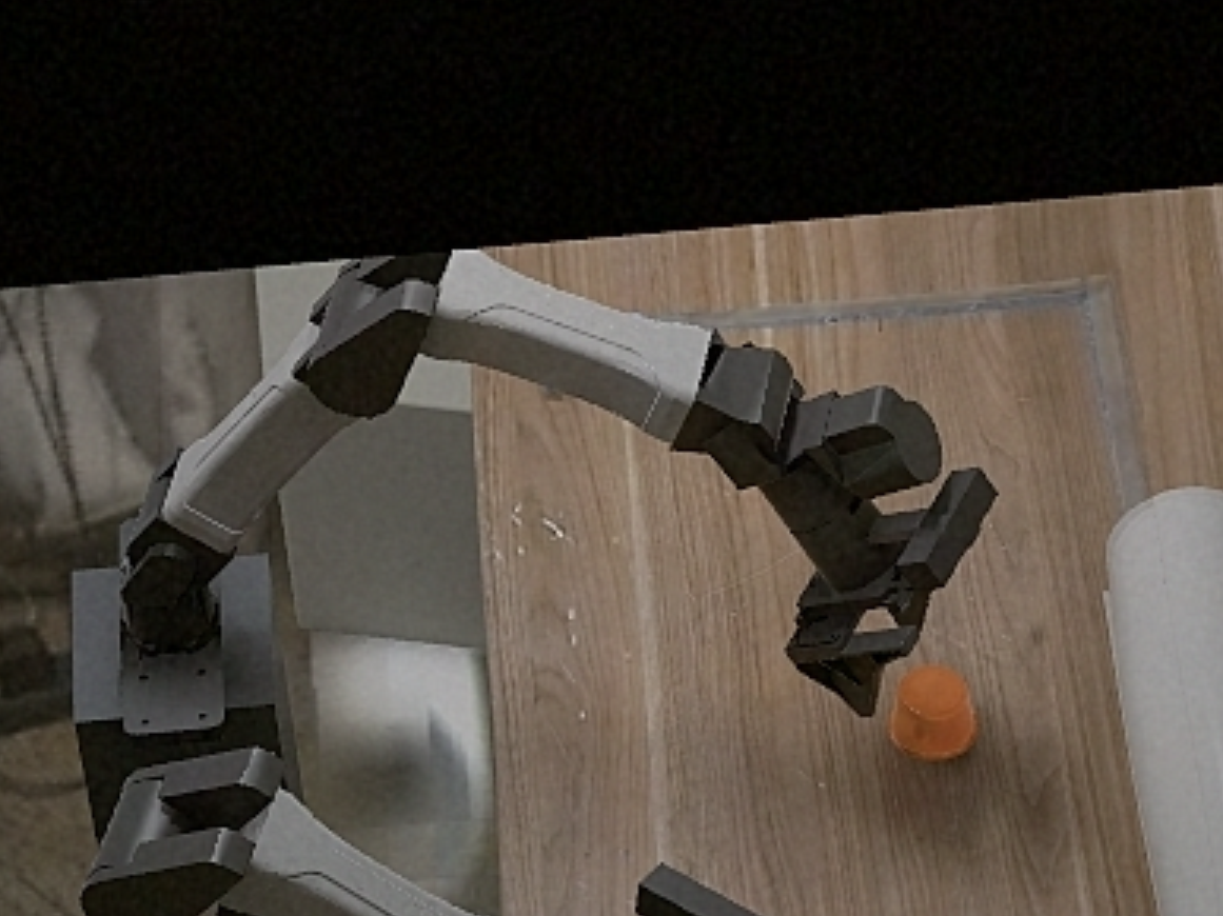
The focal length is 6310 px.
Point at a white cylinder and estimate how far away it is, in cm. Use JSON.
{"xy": [1202, 604], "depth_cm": 427.7}
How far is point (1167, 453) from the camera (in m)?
4.511
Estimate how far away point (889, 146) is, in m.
2.499
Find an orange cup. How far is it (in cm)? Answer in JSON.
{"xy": [946, 712], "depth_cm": 430.8}
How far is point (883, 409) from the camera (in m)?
4.114
